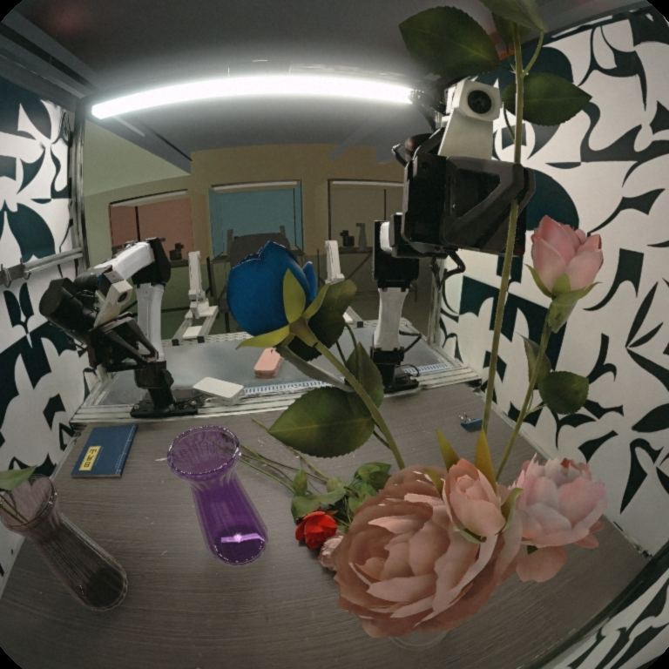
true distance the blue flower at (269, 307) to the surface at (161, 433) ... 0.689 metres
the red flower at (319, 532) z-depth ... 0.412 metres
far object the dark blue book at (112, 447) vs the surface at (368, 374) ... the dark blue book at (112, 447)
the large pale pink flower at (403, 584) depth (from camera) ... 0.074 metres
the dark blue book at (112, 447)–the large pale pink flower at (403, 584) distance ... 0.773 metres
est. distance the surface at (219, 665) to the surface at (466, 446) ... 0.623 metres
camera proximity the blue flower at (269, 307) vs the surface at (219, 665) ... the blue flower at (269, 307)
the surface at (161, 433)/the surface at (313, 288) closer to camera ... the surface at (313, 288)
